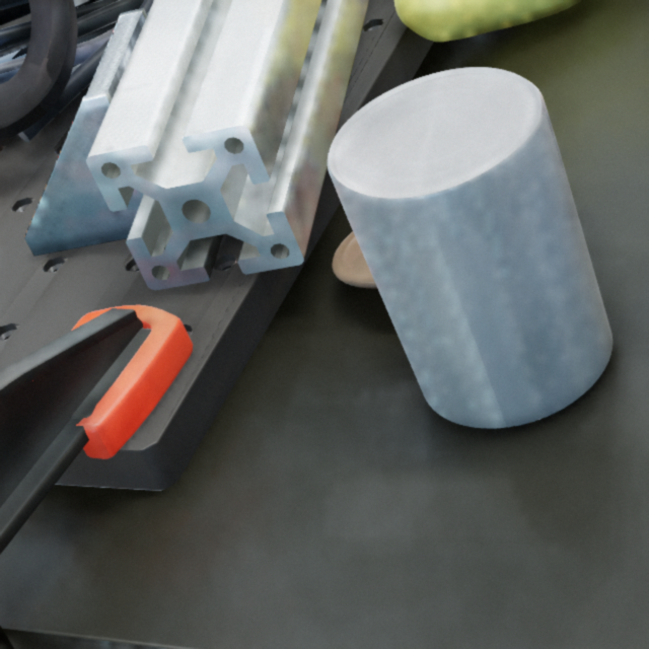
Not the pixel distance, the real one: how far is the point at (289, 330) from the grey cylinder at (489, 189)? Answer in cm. 10 cm
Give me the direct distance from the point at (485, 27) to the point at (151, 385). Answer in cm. 15 cm
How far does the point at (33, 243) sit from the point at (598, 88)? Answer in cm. 15 cm
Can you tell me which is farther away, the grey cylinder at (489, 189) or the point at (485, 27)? the point at (485, 27)
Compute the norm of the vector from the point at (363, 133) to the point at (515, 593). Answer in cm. 10 cm
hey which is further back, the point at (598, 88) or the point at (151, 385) the point at (598, 88)
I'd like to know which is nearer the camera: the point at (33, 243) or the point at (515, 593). the point at (515, 593)
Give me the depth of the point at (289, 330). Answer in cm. 43 cm
